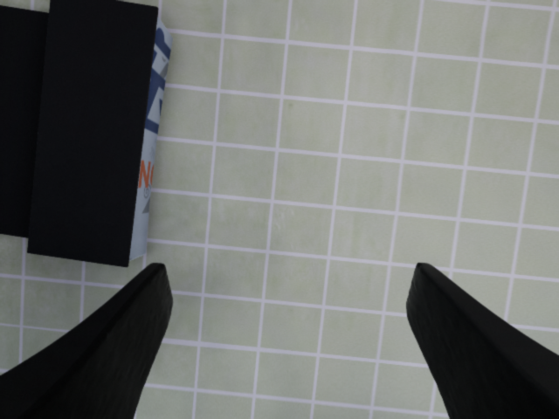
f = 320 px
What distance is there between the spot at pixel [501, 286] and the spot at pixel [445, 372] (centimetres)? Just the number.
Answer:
19.3
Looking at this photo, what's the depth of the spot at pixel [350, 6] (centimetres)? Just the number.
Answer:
23.0
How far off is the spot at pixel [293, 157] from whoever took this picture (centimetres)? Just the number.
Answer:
23.9
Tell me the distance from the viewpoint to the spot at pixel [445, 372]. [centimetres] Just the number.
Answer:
9.5
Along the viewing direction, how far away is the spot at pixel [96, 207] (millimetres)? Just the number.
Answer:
209
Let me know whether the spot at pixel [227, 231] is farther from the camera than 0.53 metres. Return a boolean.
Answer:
false
